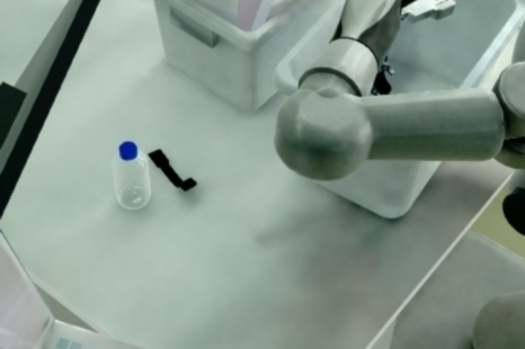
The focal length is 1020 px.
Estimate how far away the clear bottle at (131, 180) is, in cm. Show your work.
Actual size ≈ 6.1 cm
Opposite edges: (114, 182), (149, 178)
Size in pixels = √((149 - 114)² + (182 - 178)²) = 35 px
Distance = focal length · actual size / size in pixels = 1020 · 6.1 / 35 = 177.8 cm
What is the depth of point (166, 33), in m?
1.97
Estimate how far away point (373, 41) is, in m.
1.42
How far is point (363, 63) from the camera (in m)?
1.38
